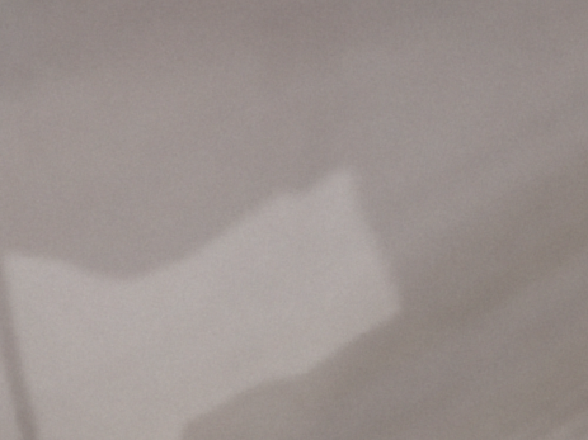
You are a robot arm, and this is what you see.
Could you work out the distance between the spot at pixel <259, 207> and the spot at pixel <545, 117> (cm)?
~4 centimetres
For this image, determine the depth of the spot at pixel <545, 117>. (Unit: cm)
Somewhere near 6 centimetres.
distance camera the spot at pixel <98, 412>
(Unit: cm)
Roughly 7 centimetres.
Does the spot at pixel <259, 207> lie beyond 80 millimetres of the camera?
No.
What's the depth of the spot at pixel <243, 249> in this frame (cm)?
6 centimetres from the camera.
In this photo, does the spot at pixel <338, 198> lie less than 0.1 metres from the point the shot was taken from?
Yes.
